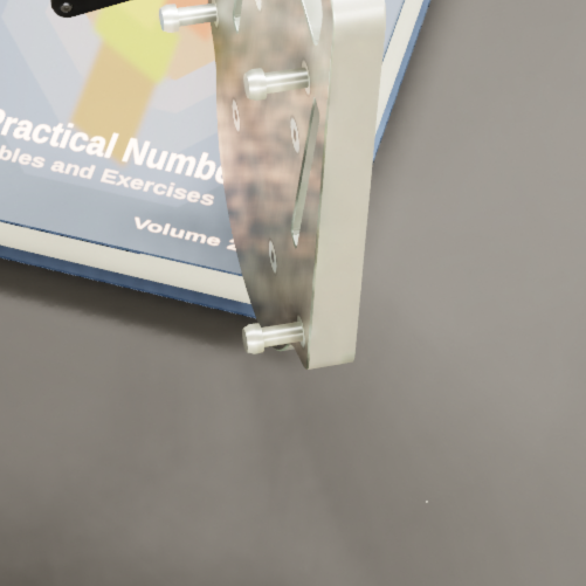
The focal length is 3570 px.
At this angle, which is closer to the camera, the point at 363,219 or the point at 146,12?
the point at 363,219

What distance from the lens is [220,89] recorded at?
1.567m

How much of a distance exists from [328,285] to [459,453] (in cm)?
19.9

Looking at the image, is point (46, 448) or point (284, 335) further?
point (46, 448)

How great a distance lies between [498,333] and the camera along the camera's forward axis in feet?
5.369

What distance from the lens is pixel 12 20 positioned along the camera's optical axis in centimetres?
169.8

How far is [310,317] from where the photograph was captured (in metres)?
1.452

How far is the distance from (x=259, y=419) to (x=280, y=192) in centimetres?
18.9

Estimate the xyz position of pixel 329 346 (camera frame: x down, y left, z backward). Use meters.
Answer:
(0.022, -0.015, -1.468)

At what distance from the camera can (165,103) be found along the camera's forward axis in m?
1.664

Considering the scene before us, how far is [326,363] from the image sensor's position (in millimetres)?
1475

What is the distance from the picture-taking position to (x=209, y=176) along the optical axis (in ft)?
5.389

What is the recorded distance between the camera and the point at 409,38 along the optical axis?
1.711 m

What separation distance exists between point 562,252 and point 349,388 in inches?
4.66

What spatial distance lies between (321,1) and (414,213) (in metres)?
0.308

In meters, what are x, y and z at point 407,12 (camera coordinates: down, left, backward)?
(-0.134, -0.055, -1.701)
